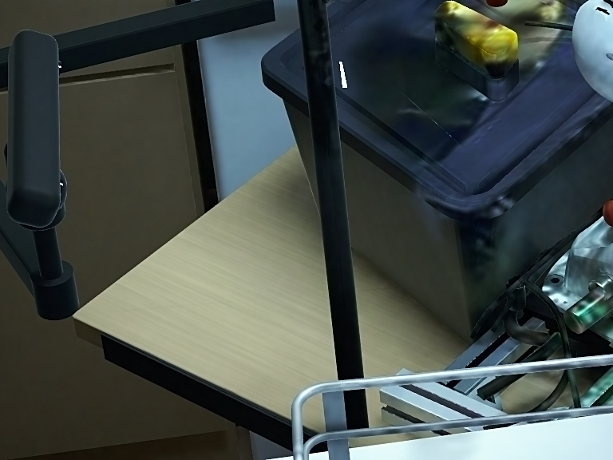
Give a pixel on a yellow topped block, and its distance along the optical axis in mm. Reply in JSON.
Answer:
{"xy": [491, 74], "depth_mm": 2372}

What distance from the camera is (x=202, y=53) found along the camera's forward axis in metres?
2.883

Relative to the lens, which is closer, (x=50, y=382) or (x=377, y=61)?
(x=377, y=61)

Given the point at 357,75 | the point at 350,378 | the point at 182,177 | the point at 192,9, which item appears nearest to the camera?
the point at 192,9

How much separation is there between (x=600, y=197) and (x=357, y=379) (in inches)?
26.90

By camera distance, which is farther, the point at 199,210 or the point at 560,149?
the point at 199,210

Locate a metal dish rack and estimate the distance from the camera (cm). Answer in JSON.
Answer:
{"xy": [334, 442], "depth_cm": 189.0}

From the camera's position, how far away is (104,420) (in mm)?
3227

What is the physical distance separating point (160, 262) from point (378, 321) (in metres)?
0.251

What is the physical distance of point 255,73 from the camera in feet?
9.520

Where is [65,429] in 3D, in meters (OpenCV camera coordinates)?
(-0.310, 0.257, 3.229)

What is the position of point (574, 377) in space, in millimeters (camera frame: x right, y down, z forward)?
(241, 133, 2252)

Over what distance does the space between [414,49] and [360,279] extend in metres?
0.235

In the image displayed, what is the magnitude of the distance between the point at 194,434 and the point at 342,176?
1.191 metres

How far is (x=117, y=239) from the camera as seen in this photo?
3.063 meters

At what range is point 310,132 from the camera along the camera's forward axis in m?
2.475

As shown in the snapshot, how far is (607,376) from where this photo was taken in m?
2.294

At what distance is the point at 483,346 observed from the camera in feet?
7.692

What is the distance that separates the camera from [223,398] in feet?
7.834
